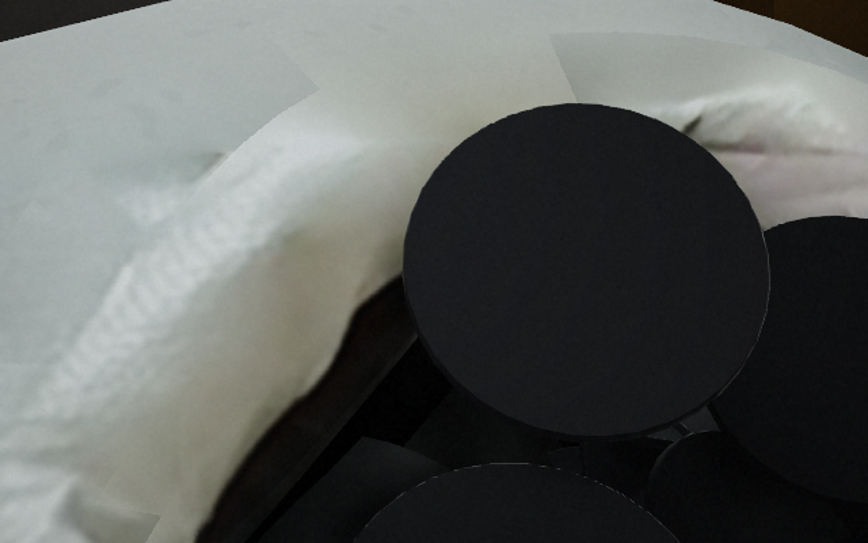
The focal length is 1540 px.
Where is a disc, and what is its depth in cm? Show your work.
Location: (616, 338)
Edge pixels: (403, 272), (768, 272)
Size in the image = 768 - 403 = 365 px
True size: about 7.5 cm
Depth = focal length * true size / size in the image = 1540 * 7.5 / 365 = 31.6 cm
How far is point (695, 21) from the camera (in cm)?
44.0
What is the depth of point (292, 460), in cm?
29.3
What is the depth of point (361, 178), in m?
0.340
